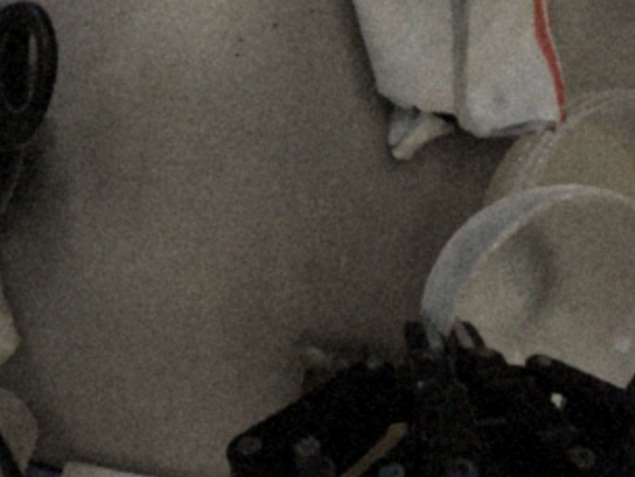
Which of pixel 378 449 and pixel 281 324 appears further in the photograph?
pixel 378 449

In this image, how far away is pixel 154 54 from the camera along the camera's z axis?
26.4 centimetres

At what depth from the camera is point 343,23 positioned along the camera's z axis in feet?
0.892

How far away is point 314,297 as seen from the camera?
32.3 cm

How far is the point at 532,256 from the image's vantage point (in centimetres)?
21.0

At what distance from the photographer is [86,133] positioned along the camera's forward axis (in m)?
0.272

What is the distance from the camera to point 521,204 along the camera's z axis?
13.6 centimetres

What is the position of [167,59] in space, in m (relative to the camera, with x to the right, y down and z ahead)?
(-0.111, -0.132, 0.266)

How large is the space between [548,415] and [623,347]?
0.465 feet

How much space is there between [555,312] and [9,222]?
16.30 inches

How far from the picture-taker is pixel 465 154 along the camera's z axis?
1.001ft

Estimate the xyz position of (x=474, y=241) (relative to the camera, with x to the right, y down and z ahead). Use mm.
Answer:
(57, 1, 140)

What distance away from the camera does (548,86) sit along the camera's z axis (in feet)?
0.792

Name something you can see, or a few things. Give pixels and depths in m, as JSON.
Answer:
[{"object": "large plastic bowl", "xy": [519, 154], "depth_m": 0.246}, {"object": "black pot", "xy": [7, 127], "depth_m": 0.168}, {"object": "white towel", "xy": [422, 5], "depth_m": 0.252}]

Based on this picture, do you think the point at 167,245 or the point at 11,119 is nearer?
the point at 11,119

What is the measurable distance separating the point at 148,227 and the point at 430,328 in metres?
0.235

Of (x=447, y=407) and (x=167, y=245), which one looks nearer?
(x=447, y=407)

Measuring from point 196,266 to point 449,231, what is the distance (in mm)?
204
